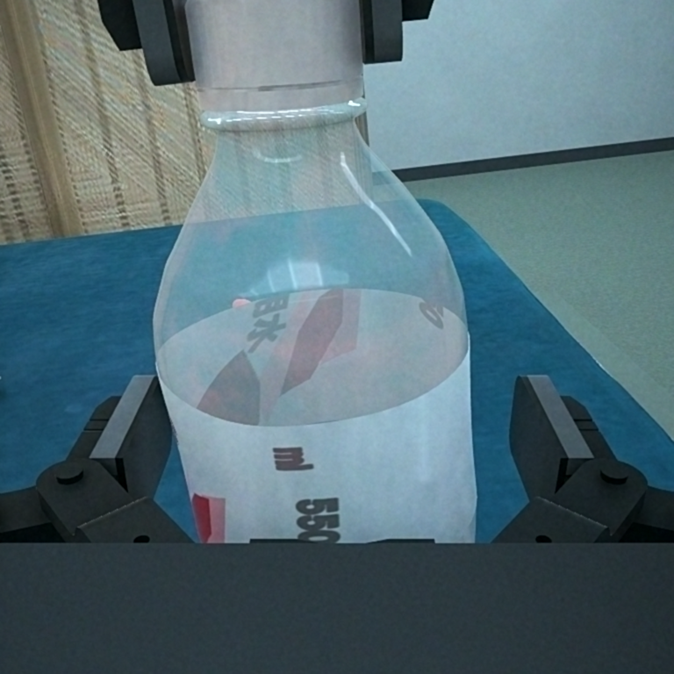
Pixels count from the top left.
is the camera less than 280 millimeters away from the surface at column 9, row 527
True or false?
true

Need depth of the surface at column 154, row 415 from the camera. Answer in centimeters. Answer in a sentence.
The surface at column 154, row 415 has a depth from the camera of 16.4 centimeters.

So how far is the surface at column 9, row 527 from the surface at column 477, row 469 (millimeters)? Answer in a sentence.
Taking depth into account, the surface at column 9, row 527 and the surface at column 477, row 469 are 278 millimeters apart.

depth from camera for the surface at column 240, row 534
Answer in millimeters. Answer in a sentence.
The camera sees the surface at column 240, row 534 at a depth of 146 millimeters.

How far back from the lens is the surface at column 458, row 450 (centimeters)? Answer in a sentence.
The z-distance from the camera to the surface at column 458, row 450 is 15.3 centimeters.

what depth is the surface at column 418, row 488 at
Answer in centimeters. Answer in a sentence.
The surface at column 418, row 488 sits 14.4 centimeters from the camera.

